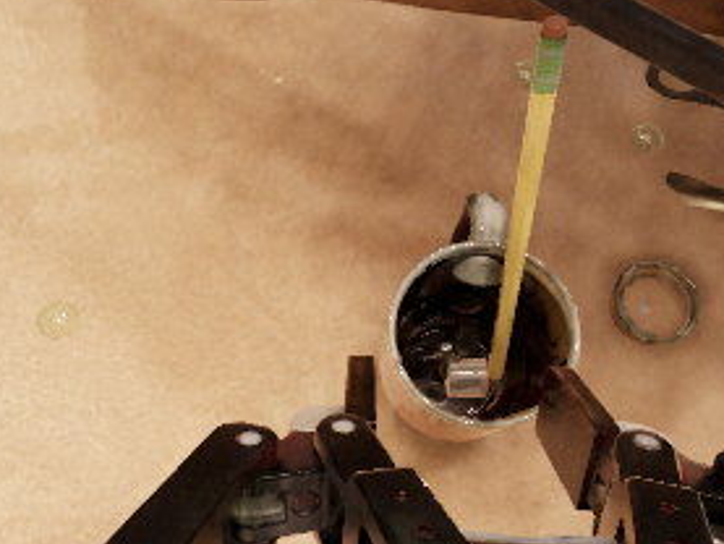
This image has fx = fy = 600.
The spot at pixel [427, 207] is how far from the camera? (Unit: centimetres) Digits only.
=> 34.0
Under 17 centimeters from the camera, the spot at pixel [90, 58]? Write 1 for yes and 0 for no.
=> 0
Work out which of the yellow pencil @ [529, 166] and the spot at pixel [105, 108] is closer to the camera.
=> yellow pencil @ [529, 166]
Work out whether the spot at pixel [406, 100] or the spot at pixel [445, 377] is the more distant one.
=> spot at pixel [406, 100]
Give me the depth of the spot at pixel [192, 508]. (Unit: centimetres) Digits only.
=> 9.2
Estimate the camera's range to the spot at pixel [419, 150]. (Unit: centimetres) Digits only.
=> 35.6
